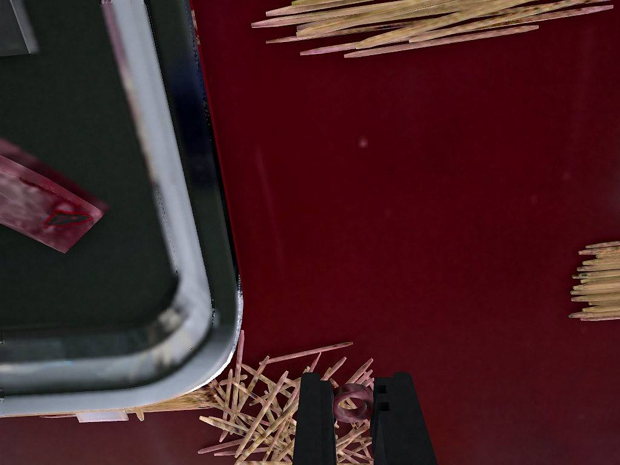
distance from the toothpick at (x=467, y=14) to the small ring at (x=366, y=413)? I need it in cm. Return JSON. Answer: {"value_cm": 8.5}
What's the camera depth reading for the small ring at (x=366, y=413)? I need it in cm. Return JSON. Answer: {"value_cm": 10.4}
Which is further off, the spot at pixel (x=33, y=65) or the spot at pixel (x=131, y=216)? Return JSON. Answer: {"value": "spot at pixel (x=131, y=216)"}
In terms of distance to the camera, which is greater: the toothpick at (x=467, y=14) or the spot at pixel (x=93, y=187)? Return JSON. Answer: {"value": "spot at pixel (x=93, y=187)"}
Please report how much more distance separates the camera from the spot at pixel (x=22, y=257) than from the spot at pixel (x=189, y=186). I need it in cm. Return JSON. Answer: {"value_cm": 2.8}
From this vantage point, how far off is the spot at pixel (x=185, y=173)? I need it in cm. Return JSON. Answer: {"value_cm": 11.1}
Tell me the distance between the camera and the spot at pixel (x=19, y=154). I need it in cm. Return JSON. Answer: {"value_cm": 12.4}
